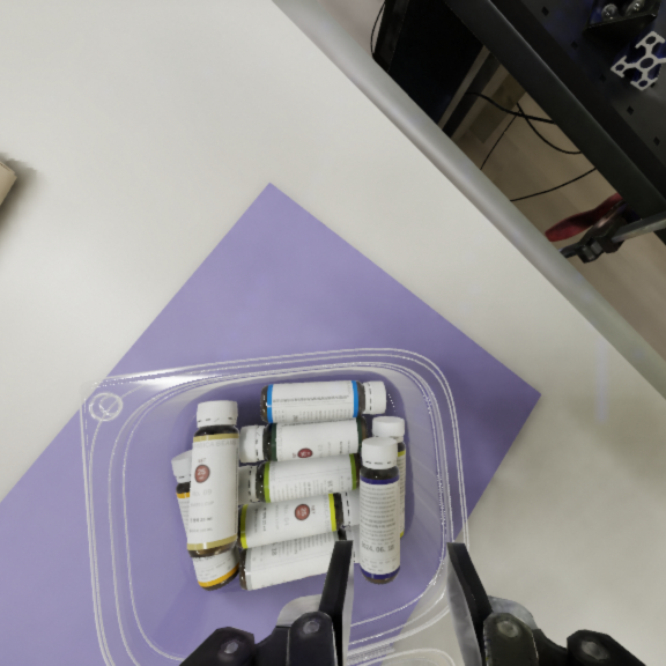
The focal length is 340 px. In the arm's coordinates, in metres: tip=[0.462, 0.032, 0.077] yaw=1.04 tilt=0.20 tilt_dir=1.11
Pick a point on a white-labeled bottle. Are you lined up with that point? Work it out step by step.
White-labeled bottle: pixel (375, 571)
Spot straight below the gripper: (368, 494)
Gap right in the picture ~ 0.003 m
Gap up in the picture ~ -0.042 m
Picture right, in the arm's axes = (cos(yaw), sin(yaw)) = (cos(1.04), sin(1.04)) = (0.506, 0.862)
Picture up, in the arm's axes = (-sin(yaw), cos(yaw)) = (-0.862, 0.506)
Move = gap right * picture right + gap up * picture up = 0.003 * (0.506, 0.862) + (-0.042) * (-0.862, 0.506) = (0.038, -0.019) m
Goal = tip + move = (0.462, 0.032) + (0.038, -0.019) = (0.500, 0.013) m
Distance to move = sqrt(0.038**2 + (-0.019)**2) = 0.042 m
Lined up (within 0.02 m)? 0.042 >= 0.02, so no
